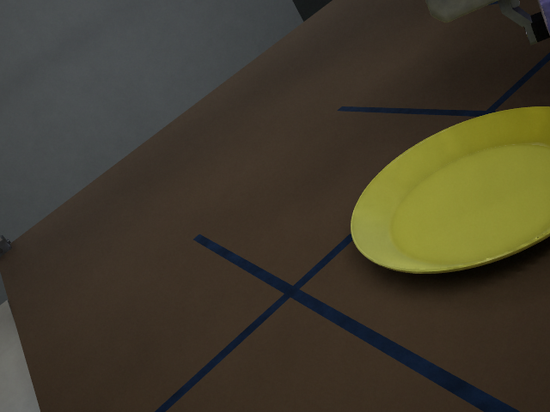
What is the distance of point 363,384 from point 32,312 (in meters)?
0.505

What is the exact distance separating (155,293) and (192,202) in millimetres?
172

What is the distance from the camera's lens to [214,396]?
42.4cm

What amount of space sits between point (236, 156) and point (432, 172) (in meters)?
0.346

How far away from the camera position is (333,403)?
36.3 cm

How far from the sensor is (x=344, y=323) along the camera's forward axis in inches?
16.43

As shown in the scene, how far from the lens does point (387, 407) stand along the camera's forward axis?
0.341 m

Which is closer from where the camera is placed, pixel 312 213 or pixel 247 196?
pixel 312 213

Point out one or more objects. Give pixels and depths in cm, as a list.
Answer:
- yellow plate (441, 204): 46.5 cm

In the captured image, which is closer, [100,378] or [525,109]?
[525,109]

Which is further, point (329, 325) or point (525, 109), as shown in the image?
point (525, 109)

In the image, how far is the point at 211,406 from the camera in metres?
0.417

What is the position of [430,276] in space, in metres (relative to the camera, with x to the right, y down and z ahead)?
(0.105, 0.048, 0.411)

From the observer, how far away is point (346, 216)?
0.530 metres

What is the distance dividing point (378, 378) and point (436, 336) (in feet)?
0.142

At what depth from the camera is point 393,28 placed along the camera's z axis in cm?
89.6

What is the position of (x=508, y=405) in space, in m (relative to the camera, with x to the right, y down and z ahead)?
(0.116, 0.100, 0.304)

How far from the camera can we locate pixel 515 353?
0.327 meters
